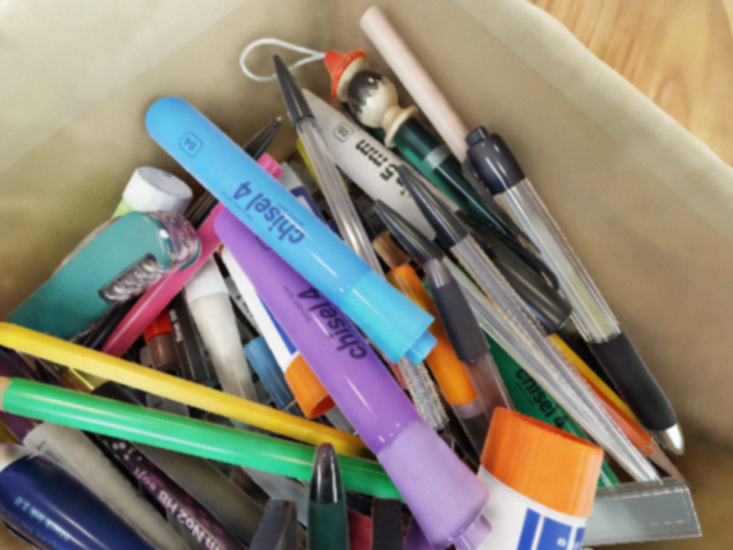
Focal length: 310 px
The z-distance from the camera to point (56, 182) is 107mm.
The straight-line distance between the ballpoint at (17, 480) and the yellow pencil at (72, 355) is 34mm.
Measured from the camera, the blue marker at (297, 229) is 90mm away.
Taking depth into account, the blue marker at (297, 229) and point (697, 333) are 119mm apart.
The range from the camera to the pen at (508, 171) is 93mm.
